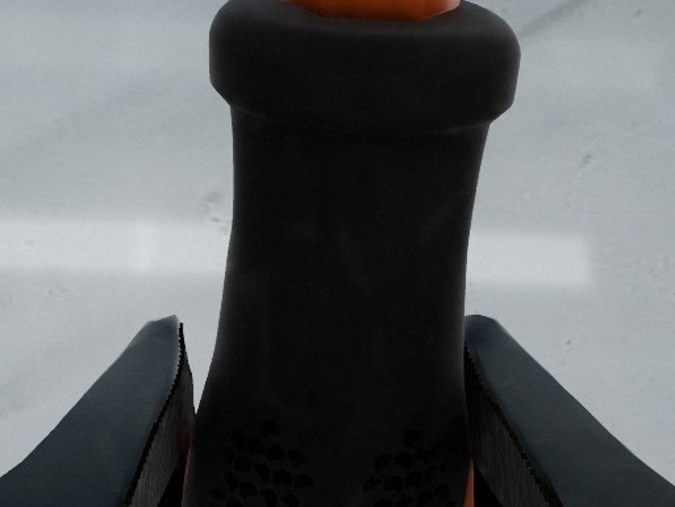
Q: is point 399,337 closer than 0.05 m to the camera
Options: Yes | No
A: No
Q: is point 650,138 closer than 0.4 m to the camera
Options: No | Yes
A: Yes
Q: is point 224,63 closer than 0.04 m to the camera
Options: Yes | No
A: No
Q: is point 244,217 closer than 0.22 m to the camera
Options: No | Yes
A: Yes
